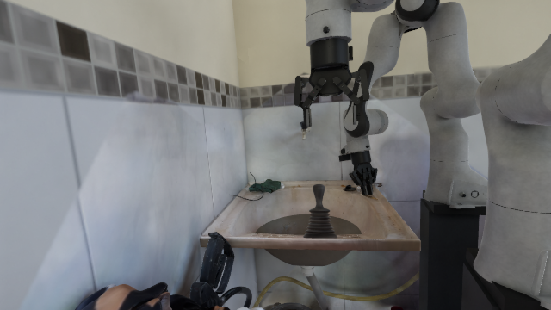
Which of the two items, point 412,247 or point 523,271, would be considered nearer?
point 523,271

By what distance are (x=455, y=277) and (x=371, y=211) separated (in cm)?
33.4

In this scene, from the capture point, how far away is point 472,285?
21.19 inches

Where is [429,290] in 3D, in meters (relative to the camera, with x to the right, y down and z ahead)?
(0.530, 0.467, 0.925)

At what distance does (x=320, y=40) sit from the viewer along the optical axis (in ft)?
1.652

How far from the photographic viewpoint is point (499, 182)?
463 mm

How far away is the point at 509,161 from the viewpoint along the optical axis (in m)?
0.448

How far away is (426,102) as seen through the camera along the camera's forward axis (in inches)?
36.35

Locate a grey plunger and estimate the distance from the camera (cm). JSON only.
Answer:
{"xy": [319, 215], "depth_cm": 85.9}

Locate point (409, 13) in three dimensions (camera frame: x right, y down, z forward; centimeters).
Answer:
(40.3, -42.7, 80.8)

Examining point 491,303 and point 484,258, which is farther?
point 484,258

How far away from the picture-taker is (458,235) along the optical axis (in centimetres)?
87.1

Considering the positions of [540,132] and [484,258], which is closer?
[540,132]

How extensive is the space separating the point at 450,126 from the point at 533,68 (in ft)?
1.813

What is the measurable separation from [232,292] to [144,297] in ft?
1.243

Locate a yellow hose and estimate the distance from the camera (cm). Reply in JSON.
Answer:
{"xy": [374, 298], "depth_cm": 115.9}

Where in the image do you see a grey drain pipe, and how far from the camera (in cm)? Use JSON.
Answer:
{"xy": [320, 297], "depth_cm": 109.3}

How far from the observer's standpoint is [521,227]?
1.451 ft

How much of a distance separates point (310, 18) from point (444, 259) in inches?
34.50

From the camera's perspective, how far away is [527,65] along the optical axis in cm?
39.7
